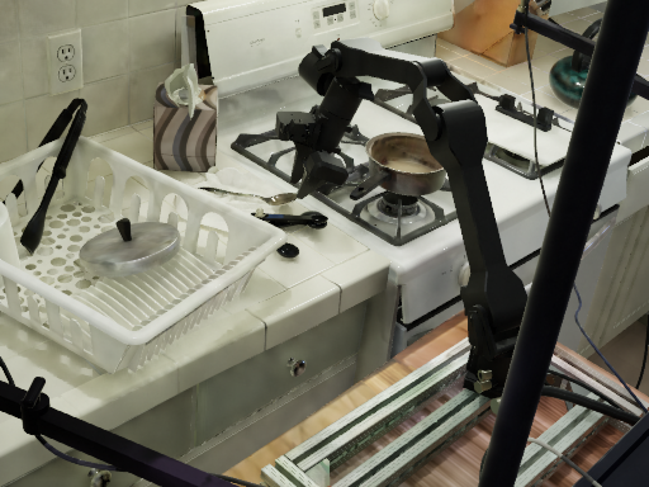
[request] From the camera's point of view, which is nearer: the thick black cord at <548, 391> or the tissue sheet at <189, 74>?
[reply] the thick black cord
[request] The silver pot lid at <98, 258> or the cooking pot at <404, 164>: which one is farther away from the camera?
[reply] the cooking pot
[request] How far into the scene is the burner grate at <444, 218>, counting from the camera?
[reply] 1.66 metres
